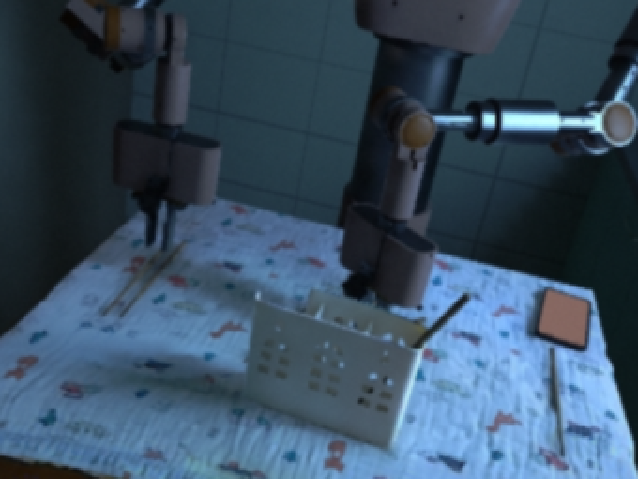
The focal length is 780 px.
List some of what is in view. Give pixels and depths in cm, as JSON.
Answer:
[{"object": "white utensil holder", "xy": [267, 374], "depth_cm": 89.9}, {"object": "smartphone", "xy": [563, 324], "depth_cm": 120.4}]

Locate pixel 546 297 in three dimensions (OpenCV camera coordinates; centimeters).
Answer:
(37.4, 9.6, 127.3)

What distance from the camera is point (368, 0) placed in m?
1.294

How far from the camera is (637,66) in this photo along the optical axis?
1132 millimetres

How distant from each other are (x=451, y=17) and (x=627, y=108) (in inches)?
13.19

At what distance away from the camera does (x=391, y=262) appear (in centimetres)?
98.2

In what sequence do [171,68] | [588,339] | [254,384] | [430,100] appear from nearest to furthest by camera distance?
1. [254,384]
2. [171,68]
3. [588,339]
4. [430,100]

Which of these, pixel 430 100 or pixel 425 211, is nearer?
pixel 430 100

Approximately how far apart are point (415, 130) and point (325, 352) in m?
0.288

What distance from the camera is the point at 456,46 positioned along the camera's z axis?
1.289 m

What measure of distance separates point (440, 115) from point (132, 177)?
417 millimetres

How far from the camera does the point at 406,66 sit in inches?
53.04

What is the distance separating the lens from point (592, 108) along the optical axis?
3.603 feet

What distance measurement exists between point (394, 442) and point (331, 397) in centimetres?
9.5

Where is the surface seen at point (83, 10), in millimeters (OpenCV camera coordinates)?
(-362, -351, 1199)

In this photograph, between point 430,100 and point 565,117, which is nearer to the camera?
point 565,117

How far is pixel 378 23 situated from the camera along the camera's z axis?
130.2 centimetres

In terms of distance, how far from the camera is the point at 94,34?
4.028ft
